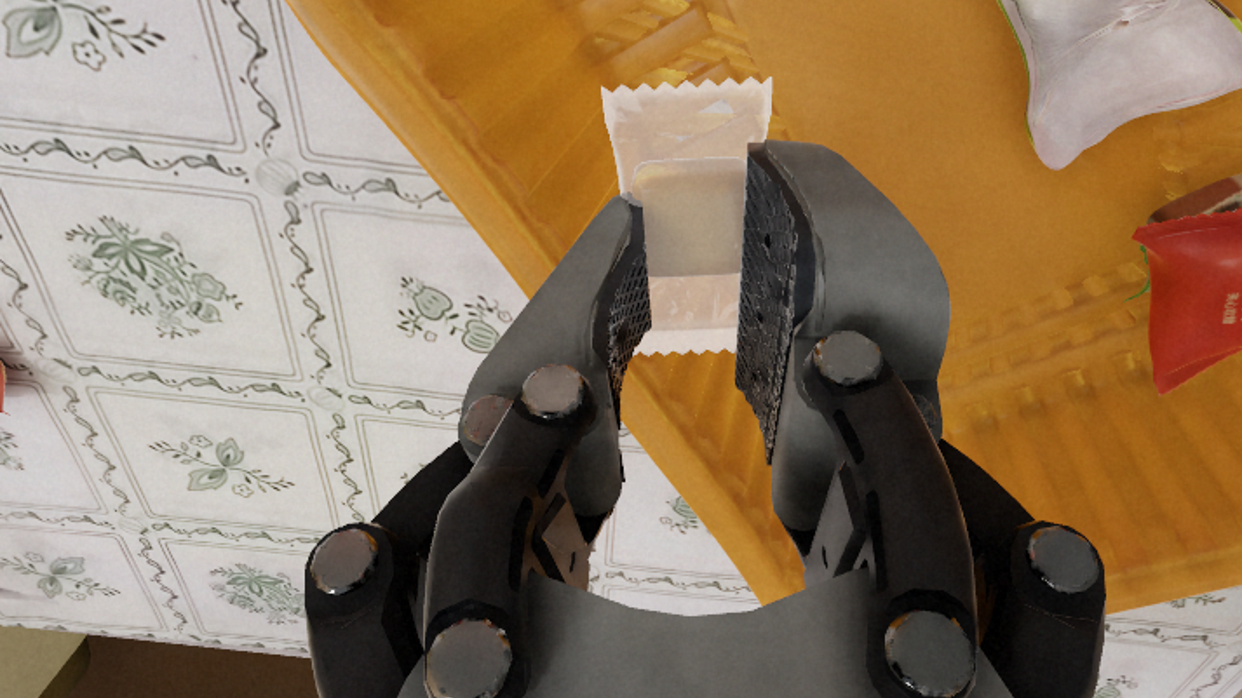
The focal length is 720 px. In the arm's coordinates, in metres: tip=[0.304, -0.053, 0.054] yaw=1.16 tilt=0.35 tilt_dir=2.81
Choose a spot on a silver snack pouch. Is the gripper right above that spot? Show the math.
Silver snack pouch: at (1136, 14)
Where the gripper would land: (698, 82)
Offset right in the picture ≈ 0.095 m
Offset up in the picture ≈ 0.019 m
Picture right, in the arm's axes = (cos(yaw), sin(yaw)) = (cos(1.16), sin(1.16)) = (0.399, 0.917)
Picture up, in the arm's axes = (-sin(yaw), cos(yaw)) = (-0.917, 0.399)
Move = offset right × picture right + offset up × picture up = 0.095 × (0.399, 0.917) + 0.019 × (-0.917, 0.399) = (0.020, 0.095) m
New position = tip + move = (0.304, -0.053) + (0.020, 0.095) = (0.324, 0.042) m
Distance to move = √(0.020² + 0.095²) = 0.097 m
Lined up (within 0.02 m)? 0.097 ≥ 0.02, so no
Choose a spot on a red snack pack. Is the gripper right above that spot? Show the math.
Red snack pack: at (1195, 288)
Where the gripper would land: (698, 82)
Offset right in the picture ≈ 0.124 m
Offset up in the picture ≈ -0.042 m
Picture right, in the arm's axes = (cos(yaw), sin(yaw)) = (cos(1.16), sin(1.16)) = (0.399, 0.917)
Picture up, in the arm's axes = (-sin(yaw), cos(yaw)) = (-0.917, 0.399)
Move = offset right × picture right + offset up × picture up = 0.124 × (0.399, 0.917) + (-0.042) × (-0.917, 0.399) = (0.088, 0.097) m
New position = tip + move = (0.304, -0.053) + (0.088, 0.097) = (0.392, 0.044) m
Distance to move = √(0.088² + 0.097²) = 0.131 m
Lined up (within 0.02 m)? 0.131 ≥ 0.02, so no
